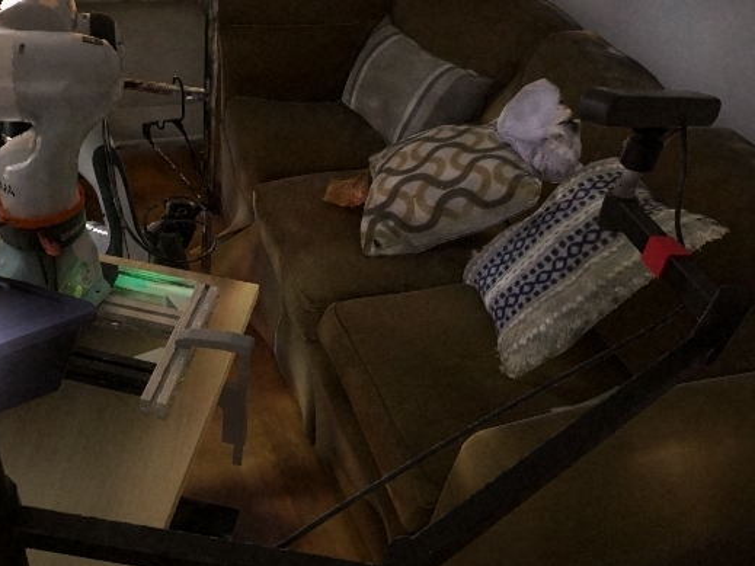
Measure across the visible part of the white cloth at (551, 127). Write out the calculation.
Actual span ≈ 15.8 cm
Opposite edges: (521, 156), (570, 110)
Apparent span = √((570 − 521)² + (156 − 110)²) = 67 px
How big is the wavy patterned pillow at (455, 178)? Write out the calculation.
Actual span ≈ 39.5 cm
Opposite edges: (363, 211), (520, 156)
Apparent span = √((520 − 363)² + (211 − 156)²) = 166 px
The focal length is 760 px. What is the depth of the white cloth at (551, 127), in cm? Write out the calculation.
Depth = focal length × actual span ÷ apparent span = 760 × 15.8 ÷ 67 = 179.2 cm
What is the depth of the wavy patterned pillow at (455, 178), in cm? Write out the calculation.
Depth = focal length × actual span ÷ apparent span = 760 × 39.5 ÷ 166 = 180.8 cm
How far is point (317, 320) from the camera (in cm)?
186.9
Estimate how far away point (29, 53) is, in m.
0.93
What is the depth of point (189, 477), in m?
1.98
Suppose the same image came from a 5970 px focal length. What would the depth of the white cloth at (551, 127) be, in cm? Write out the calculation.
Depth = focal length × actual span ÷ apparent span = 5970 × 15.8 ÷ 67 = 1407.9 cm
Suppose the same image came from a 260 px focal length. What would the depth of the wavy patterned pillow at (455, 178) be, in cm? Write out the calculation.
Depth = focal length × actual span ÷ apparent span = 260 × 39.5 ÷ 166 = 61.9 cm
